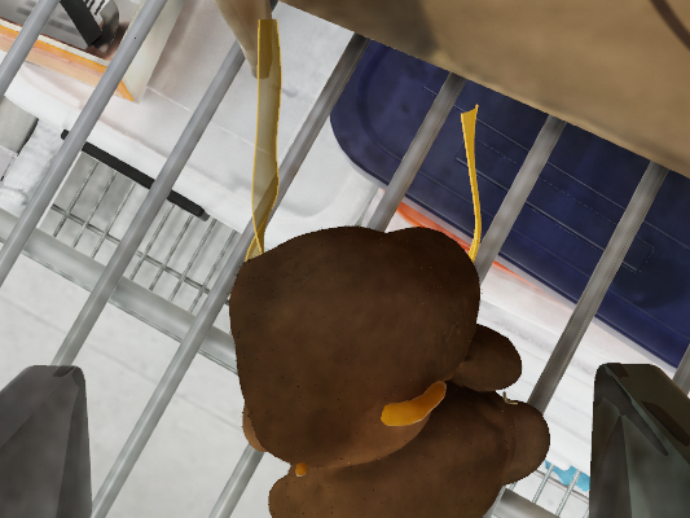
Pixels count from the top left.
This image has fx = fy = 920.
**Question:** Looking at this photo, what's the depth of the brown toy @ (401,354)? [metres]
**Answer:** 0.128 m

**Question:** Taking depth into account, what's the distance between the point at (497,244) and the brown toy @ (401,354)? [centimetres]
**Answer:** 4.4 cm

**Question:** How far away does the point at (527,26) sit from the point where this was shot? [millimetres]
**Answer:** 133 mm

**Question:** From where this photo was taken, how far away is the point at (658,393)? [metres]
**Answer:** 0.099 m

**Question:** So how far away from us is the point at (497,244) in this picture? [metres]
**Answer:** 0.165 m

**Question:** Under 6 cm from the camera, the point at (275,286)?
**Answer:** no

